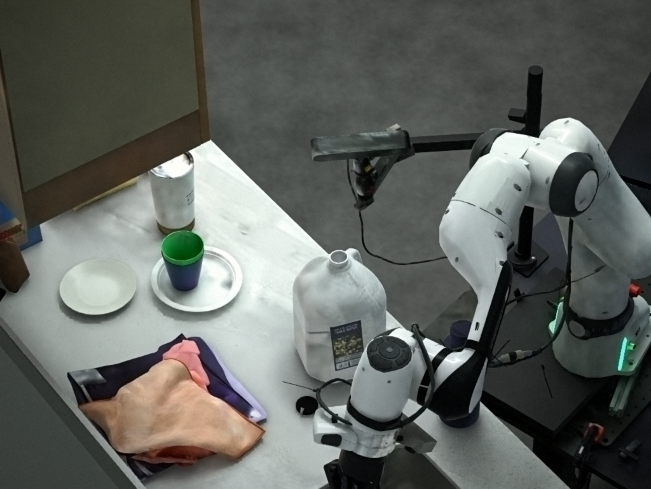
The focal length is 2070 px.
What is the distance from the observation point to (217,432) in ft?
11.67

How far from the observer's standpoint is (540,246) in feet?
13.50

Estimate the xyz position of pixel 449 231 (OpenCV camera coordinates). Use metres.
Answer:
(0.192, -0.020, 3.207)

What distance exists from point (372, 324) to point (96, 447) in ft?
1.73

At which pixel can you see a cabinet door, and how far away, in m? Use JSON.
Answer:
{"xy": [202, 76], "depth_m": 3.317}

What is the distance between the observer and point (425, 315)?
197.19 inches

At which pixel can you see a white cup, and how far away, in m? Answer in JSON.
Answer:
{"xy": [176, 196], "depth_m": 3.882}

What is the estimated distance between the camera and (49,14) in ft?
9.96

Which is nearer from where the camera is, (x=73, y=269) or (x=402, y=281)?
(x=73, y=269)

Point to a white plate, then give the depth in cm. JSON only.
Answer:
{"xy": [214, 269], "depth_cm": 390.1}

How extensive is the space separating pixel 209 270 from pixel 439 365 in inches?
33.94

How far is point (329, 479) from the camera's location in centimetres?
326.7

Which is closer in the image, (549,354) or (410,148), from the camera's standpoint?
(410,148)

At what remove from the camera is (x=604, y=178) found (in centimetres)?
343.1

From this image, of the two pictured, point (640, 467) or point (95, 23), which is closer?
point (95, 23)

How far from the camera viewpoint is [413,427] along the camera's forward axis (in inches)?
127.26

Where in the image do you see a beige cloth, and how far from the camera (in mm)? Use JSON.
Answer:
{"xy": [175, 405], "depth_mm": 3559}

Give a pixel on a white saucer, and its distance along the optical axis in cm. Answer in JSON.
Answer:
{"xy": [89, 293], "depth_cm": 385.7}

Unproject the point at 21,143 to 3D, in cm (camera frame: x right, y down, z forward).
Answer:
(-46.4, -15.4, 315.3)

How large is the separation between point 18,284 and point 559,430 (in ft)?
3.40

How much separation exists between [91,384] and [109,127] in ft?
1.82

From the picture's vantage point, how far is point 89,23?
3.09m
